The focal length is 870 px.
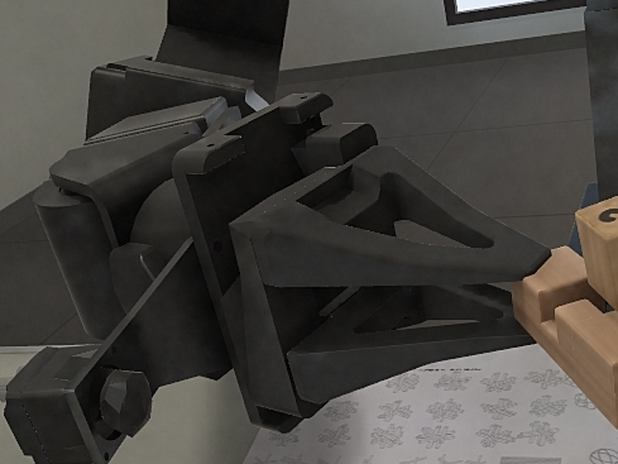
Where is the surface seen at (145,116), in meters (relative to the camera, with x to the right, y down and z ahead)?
(-0.090, -0.063, 0.495)

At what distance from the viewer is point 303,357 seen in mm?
263

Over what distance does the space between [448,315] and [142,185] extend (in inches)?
4.66

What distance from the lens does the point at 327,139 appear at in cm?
28.5

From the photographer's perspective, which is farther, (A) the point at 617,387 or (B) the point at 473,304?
(B) the point at 473,304

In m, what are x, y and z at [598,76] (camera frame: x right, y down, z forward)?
(0.228, -0.122, 0.683)

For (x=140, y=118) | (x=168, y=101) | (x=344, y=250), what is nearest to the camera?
(x=344, y=250)

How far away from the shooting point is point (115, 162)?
12.91 inches

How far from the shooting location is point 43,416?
230 mm

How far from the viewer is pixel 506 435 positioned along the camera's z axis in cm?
44.9

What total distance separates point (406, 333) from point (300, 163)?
73 mm

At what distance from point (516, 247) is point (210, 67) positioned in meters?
0.425

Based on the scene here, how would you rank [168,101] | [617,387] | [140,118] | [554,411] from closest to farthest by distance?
[617,387] → [554,411] → [140,118] → [168,101]

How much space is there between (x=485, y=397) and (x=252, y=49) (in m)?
0.312

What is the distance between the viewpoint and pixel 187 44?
2.102 feet

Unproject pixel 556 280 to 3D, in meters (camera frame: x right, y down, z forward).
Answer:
(0.065, 0.013, 0.225)

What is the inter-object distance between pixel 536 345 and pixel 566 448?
0.334ft

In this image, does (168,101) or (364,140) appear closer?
(364,140)

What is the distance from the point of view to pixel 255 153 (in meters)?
0.284

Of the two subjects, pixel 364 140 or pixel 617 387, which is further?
pixel 364 140

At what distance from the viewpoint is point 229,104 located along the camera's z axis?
1.739 feet

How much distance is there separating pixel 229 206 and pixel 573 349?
0.119 meters

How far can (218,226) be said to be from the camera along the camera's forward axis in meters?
0.273
